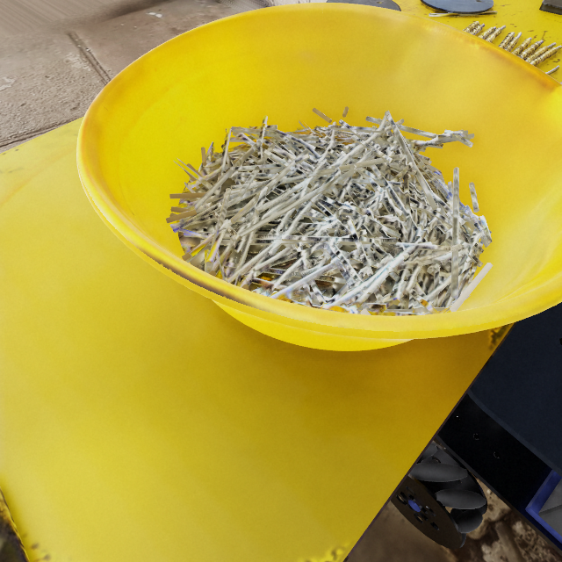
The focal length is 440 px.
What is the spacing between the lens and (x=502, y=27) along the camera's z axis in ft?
1.57

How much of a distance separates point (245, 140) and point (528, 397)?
1.378ft

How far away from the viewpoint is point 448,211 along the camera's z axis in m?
0.27

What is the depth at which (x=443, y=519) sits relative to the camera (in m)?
0.55

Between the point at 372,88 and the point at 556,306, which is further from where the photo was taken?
the point at 556,306

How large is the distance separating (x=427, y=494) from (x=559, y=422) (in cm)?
17.8

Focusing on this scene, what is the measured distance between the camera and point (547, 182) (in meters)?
0.24

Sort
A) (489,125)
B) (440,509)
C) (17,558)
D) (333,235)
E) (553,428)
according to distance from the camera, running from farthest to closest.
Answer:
1. (440,509)
2. (553,428)
3. (489,125)
4. (333,235)
5. (17,558)

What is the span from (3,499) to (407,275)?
0.691 ft

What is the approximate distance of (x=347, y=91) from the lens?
1.067ft

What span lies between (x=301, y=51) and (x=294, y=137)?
0.209 ft

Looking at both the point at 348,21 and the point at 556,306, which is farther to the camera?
the point at 556,306

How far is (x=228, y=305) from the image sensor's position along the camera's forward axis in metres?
0.15

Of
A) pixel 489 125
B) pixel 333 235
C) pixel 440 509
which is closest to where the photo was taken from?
pixel 333 235

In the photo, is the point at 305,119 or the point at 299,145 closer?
the point at 299,145

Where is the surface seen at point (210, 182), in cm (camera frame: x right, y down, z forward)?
(-4.6, -6.5, 28.6)

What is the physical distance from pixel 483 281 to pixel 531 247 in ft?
0.10

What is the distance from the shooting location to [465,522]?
1.766 ft

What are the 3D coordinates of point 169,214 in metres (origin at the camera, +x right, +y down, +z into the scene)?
(-0.068, -0.040, 0.264)

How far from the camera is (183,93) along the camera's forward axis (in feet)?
0.94

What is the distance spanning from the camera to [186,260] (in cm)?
23.1

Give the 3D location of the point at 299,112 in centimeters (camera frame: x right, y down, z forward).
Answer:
(1.4, -12.8, 33.3)
